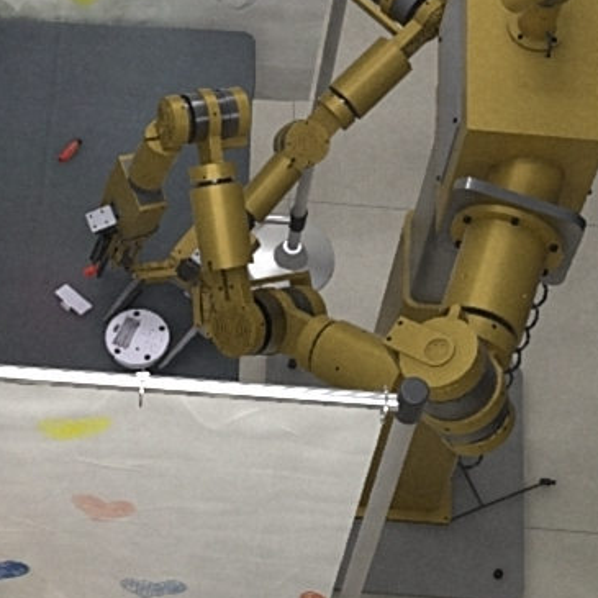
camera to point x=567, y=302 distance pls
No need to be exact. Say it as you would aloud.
Four hundred twenty-eight centimetres

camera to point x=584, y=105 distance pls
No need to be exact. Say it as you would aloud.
Two hundred eighty-eight centimetres

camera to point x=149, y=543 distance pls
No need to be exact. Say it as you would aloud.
Two hundred seventy-four centimetres

